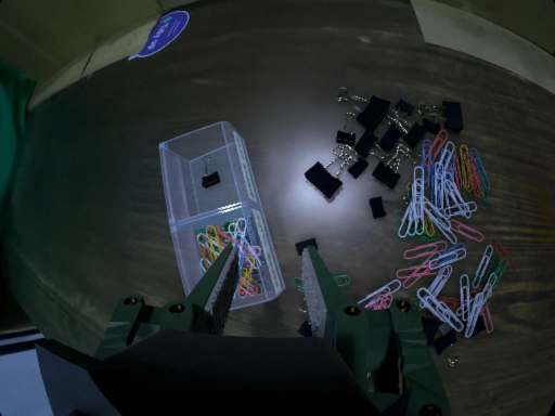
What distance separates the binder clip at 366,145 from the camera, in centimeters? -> 21.5
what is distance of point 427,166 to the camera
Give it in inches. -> 7.9
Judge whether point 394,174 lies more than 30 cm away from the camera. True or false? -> False
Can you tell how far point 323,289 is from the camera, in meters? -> 0.096
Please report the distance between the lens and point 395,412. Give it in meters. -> 0.010
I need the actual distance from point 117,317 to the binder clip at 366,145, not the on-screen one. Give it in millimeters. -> 230
